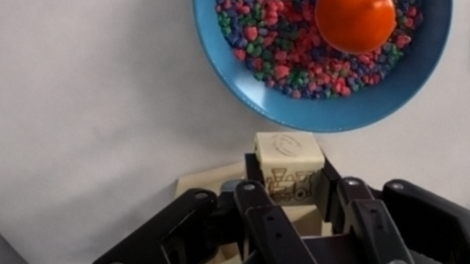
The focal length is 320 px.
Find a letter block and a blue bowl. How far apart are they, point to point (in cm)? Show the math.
Letter block: at (285, 164), depth: about 14.2 cm
Blue bowl: at (345, 115), depth: about 21.9 cm
Gap across the image: about 6.4 cm
Depth gap = 21.9 - 14.2 = 7.7 cm
Straight-line distance = sqrt(gap across the image^2 + depth gap^2) = sqrt(6.4^2 + 7.7^2) = 10.0 cm
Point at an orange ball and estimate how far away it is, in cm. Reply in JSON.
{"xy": [361, 4], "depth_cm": 16.1}
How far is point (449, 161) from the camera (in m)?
0.300
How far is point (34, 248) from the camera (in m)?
0.375
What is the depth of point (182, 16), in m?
0.247
